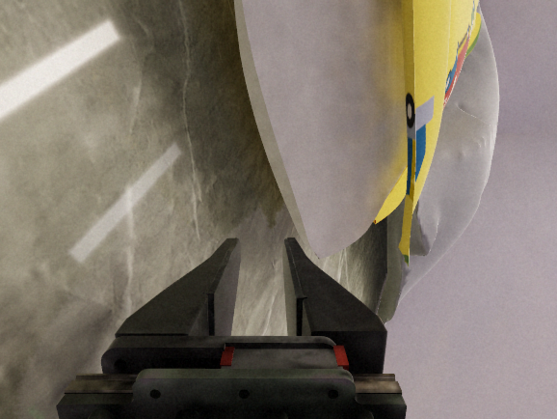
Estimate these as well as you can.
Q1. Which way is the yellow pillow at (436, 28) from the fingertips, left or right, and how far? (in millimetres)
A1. right 88

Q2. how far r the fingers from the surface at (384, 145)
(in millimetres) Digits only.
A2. 108

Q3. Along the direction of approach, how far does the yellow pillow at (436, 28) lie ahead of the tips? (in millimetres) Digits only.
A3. 47

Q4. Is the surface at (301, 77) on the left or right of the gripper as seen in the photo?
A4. right

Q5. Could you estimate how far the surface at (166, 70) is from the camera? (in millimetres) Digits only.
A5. 176

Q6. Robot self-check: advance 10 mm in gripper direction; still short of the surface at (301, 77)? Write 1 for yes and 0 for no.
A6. 1

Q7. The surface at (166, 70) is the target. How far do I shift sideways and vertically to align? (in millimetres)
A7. left 46; up 88

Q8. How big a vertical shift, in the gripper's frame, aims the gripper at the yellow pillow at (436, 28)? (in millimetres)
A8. up 110

